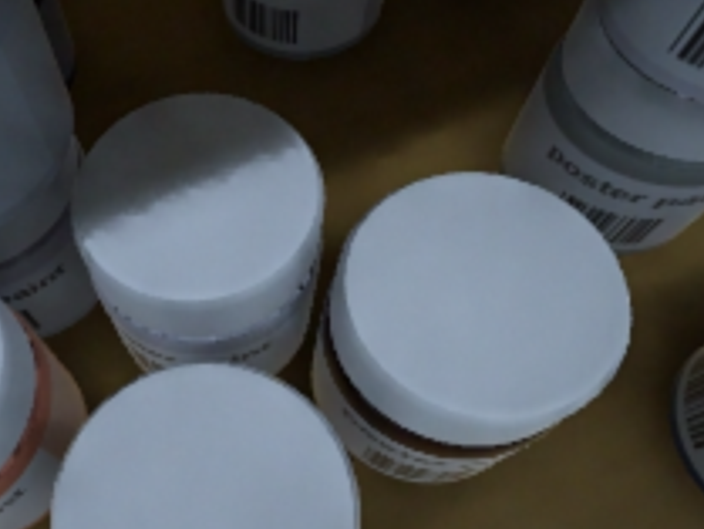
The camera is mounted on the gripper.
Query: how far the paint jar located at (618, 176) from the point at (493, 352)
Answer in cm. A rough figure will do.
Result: 6 centimetres
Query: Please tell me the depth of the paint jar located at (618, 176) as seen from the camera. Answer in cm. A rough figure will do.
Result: 15 centimetres
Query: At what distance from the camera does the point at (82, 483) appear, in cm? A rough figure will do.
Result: 9 centimetres
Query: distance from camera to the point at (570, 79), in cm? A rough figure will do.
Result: 15 centimetres
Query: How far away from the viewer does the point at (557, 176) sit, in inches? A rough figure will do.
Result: 6 inches
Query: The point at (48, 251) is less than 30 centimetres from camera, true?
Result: yes
